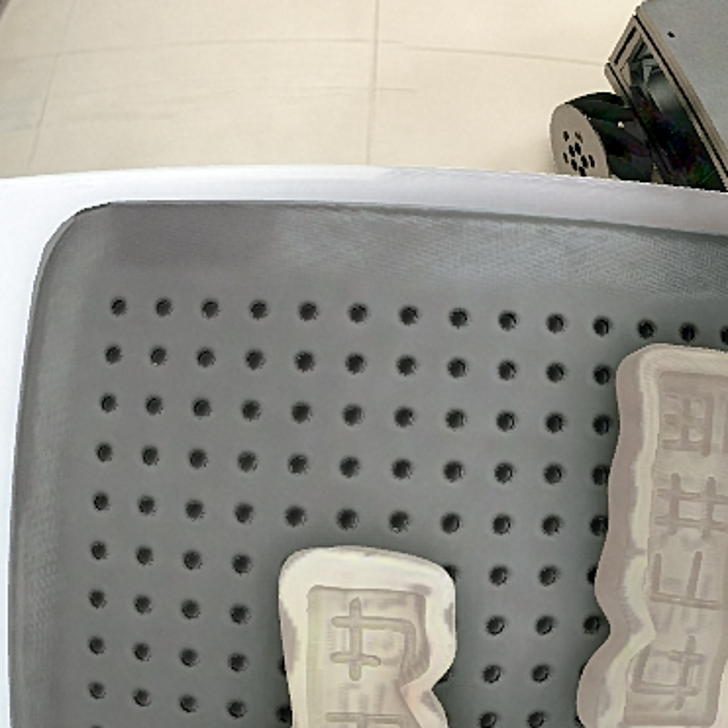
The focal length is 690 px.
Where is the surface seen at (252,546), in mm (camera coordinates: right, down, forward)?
(-28, 45, 165)

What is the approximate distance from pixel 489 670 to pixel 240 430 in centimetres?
8.8

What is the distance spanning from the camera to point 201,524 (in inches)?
6.54

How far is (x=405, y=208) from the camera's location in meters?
0.18

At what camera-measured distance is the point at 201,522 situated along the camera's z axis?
166mm

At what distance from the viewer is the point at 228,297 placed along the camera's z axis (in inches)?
6.91

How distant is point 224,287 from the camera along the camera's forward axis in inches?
6.93

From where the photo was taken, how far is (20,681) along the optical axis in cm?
15.9

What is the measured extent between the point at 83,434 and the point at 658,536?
15.0cm

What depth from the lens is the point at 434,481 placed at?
167mm

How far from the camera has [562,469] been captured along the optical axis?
0.548ft

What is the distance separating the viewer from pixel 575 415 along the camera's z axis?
169mm

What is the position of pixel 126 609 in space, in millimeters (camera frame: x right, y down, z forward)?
(-62, 63, 163)

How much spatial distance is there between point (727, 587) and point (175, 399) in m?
0.15

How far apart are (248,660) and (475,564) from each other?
0.205ft

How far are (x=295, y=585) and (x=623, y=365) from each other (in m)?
0.10

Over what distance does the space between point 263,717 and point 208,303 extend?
0.11 metres

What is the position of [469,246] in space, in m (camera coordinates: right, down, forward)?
(0.028, -0.031, 0.177)
